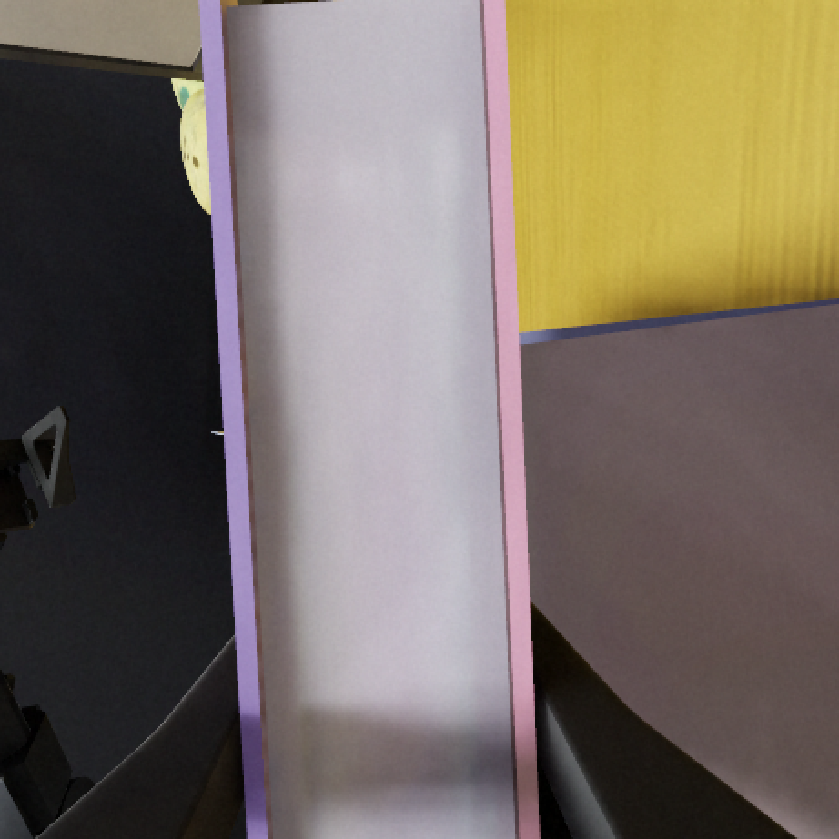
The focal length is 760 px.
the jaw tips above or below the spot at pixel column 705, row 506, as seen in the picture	Below.
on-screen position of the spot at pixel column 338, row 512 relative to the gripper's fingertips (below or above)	Above.
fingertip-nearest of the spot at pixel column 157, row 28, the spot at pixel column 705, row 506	The spot at pixel column 705, row 506.
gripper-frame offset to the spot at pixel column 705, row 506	Right: 9.6 centimeters, down: 5.7 centimeters, forward: 10.2 centimeters.
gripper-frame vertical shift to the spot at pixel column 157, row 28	Up: 5.0 centimeters.
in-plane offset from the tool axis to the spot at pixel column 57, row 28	Left: 17.6 centimeters, up: 5.0 centimeters.
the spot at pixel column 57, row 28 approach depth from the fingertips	40.5 centimeters.
